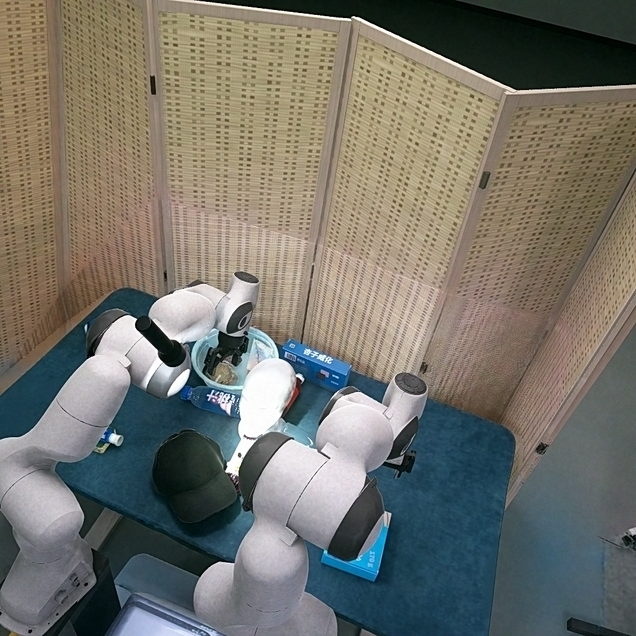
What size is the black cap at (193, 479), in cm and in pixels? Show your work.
True size: about 23.2 cm
Endpoints: (170, 435), (211, 514)
Apparent size = sqrt((211 - 170)^2 + (514 - 435)^2) = 89 px
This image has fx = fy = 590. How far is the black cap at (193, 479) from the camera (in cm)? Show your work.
Distance from the camera = focal length * true size / apparent size = 590 * 23.2 / 89 = 153.8 cm
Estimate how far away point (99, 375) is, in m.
1.049
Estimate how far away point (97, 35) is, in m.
1.619
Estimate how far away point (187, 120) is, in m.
1.613
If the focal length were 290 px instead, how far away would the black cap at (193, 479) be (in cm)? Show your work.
Distance from the camera = focal length * true size / apparent size = 290 * 23.2 / 89 = 75.6 cm
